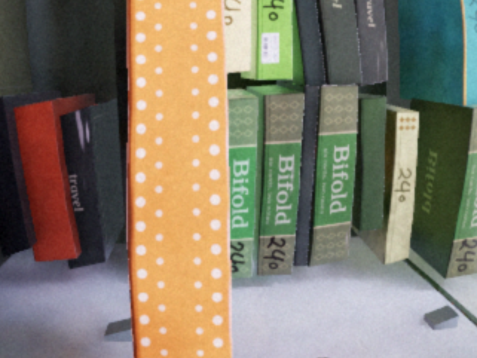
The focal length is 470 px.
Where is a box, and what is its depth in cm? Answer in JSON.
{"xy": [187, 54], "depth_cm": 12.6}
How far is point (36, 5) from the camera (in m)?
0.403
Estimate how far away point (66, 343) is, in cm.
26.5
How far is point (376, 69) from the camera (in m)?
0.295
